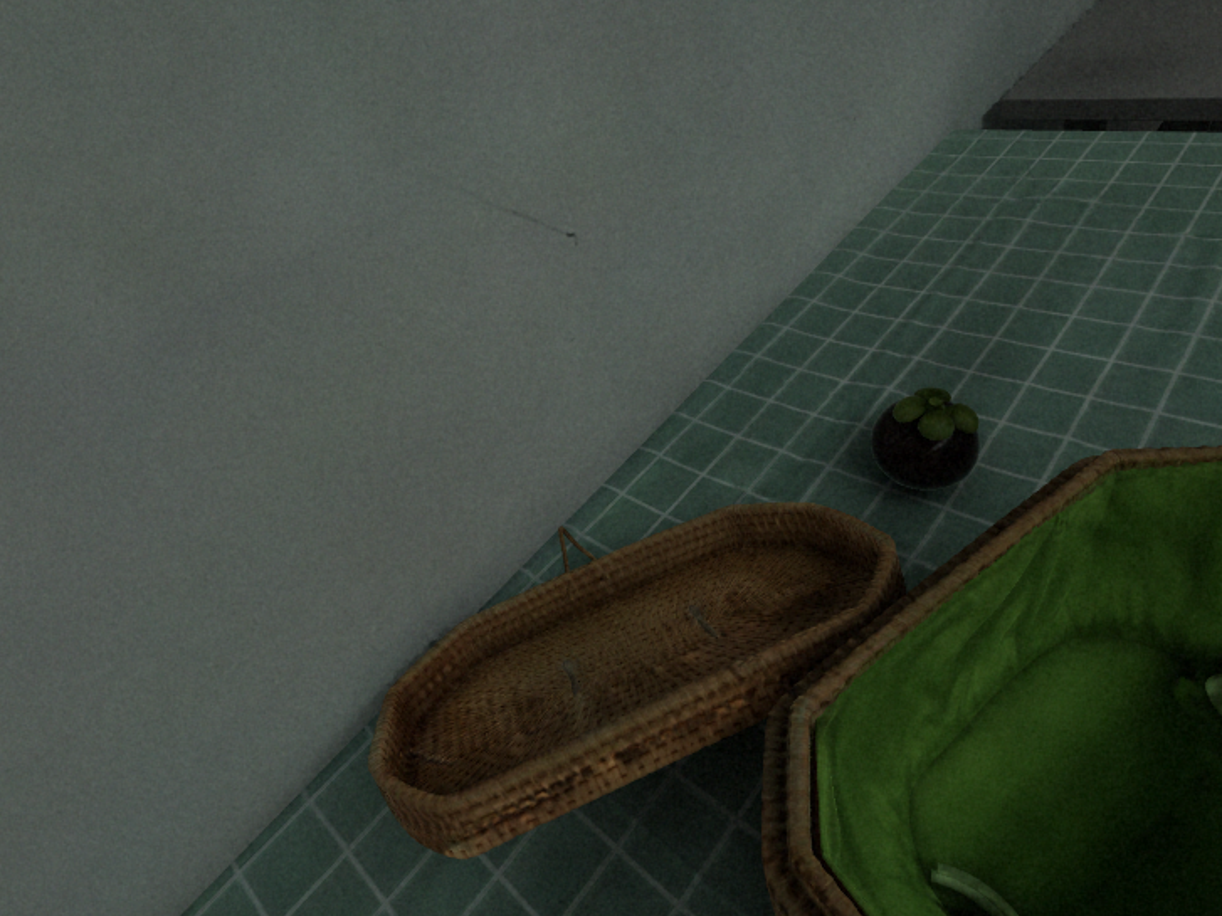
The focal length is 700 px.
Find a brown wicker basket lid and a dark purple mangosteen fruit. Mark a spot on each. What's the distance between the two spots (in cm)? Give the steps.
Brown wicker basket lid: pixel (605, 674), depth: about 36.5 cm
Dark purple mangosteen fruit: pixel (915, 456), depth: about 42.9 cm
Difference across the image: about 22.3 cm
Depth difference = 42.9 - 36.5 = 6.4 cm
Distance = sqrt(difference across the image^2 + depth difference^2) = sqrt(22.3^2 + 6.4^2) = 23.2 cm
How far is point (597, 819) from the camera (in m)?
0.358
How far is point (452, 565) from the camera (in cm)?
44.7
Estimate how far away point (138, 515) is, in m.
0.301
